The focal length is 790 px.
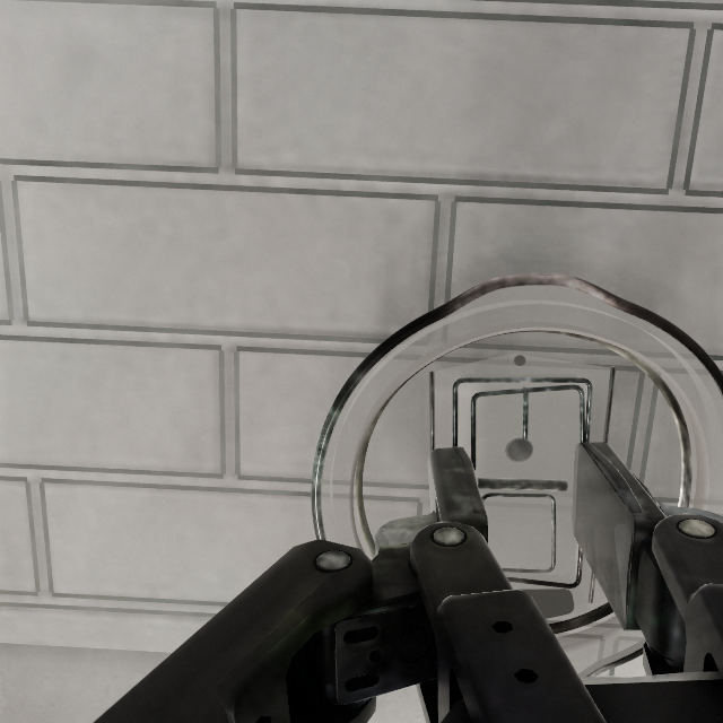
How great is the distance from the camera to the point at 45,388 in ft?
0.630

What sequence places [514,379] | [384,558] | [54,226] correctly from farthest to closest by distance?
[54,226] → [514,379] → [384,558]

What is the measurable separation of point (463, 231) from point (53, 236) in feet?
0.307

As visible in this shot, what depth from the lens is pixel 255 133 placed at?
0.173 m

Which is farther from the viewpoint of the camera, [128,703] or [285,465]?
[285,465]

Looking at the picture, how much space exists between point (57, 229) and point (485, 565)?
0.410ft

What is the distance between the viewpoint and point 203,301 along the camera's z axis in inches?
7.25

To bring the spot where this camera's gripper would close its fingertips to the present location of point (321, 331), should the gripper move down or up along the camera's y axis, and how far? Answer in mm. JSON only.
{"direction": "up", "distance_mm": 34}

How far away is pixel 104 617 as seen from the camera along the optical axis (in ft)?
0.691

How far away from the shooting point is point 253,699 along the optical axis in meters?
0.094

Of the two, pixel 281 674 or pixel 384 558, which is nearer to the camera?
pixel 281 674

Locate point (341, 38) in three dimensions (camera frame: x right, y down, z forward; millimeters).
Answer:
(-4, -68, 166)

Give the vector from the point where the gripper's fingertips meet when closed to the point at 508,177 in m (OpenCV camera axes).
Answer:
(-0.001, -0.067, 0.004)

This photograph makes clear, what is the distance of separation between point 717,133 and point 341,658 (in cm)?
13.3

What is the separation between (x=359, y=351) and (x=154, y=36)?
0.082m

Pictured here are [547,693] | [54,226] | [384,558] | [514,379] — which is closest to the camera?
[547,693]

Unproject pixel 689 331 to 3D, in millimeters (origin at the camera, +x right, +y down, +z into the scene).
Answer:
(76, -7, 182)

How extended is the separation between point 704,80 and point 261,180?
9.7 cm

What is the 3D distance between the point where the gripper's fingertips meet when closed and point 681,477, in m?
0.035

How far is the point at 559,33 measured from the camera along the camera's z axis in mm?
164

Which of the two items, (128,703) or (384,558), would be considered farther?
(384,558)

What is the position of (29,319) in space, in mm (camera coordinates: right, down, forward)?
(-79, -10, 187)

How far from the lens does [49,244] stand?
18.2 cm

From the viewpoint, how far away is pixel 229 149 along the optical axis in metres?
0.174

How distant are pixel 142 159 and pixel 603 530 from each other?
0.124m

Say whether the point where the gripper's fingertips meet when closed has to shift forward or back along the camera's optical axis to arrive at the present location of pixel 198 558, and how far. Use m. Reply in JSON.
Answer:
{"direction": "forward", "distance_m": 0.035}

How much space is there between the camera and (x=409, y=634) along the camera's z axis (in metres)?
0.118
